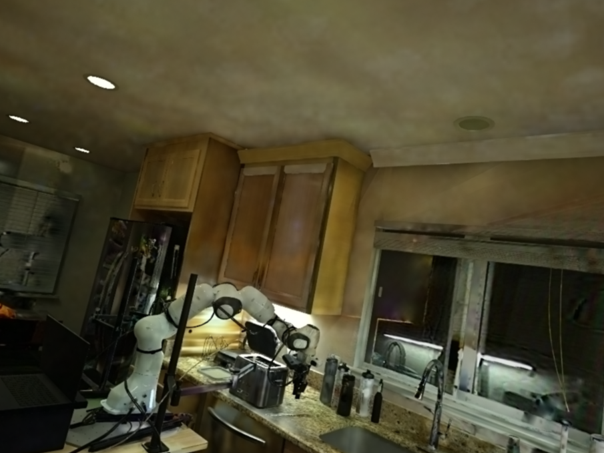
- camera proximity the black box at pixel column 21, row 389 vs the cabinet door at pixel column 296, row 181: The black box.
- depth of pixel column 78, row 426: 1.4m.
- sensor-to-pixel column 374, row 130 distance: 2.1m.
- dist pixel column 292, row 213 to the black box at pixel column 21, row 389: 1.5m.
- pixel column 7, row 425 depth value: 1.2m.
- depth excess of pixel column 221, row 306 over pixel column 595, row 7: 0.6m.
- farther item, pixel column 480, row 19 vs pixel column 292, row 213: Pixel column 292, row 213.
